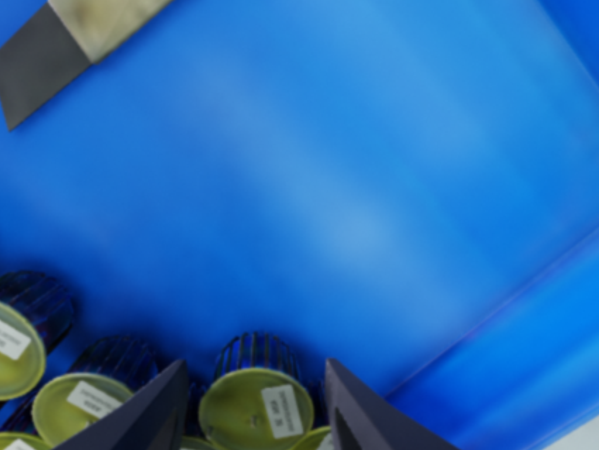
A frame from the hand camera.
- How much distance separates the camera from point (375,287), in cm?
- 11.8 centimeters
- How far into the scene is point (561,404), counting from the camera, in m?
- 0.096 meters
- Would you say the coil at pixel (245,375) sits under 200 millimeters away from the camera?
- yes
